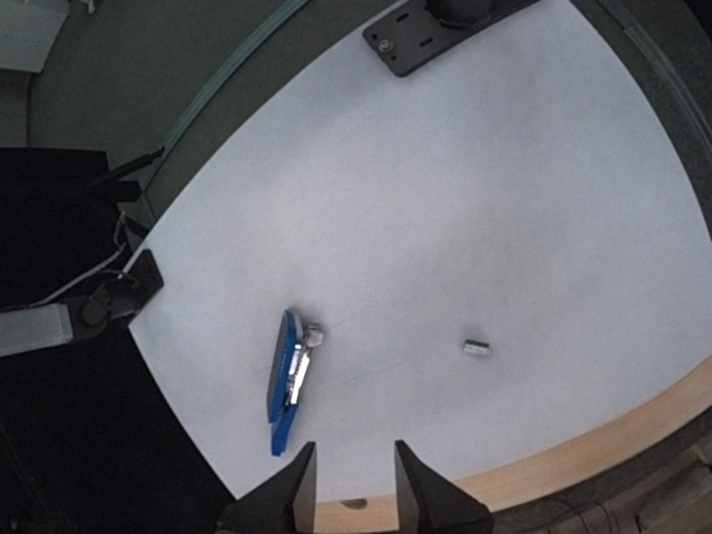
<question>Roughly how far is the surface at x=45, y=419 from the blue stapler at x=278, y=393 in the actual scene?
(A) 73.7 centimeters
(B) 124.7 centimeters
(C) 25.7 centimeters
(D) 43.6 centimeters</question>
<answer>(B) 124.7 centimeters</answer>
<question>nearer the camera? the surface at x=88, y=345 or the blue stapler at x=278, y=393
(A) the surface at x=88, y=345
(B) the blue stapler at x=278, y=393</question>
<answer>(B) the blue stapler at x=278, y=393</answer>
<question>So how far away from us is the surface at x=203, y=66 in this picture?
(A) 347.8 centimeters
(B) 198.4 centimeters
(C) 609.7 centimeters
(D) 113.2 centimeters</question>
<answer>(D) 113.2 centimeters</answer>
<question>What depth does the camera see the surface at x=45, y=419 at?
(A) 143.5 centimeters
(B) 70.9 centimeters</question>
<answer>(B) 70.9 centimeters</answer>
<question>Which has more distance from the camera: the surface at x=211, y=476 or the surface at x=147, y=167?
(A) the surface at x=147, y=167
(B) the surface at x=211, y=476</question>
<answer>(A) the surface at x=147, y=167</answer>
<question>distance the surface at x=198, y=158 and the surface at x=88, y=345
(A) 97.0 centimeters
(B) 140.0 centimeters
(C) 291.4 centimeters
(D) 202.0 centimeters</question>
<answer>(A) 97.0 centimeters</answer>
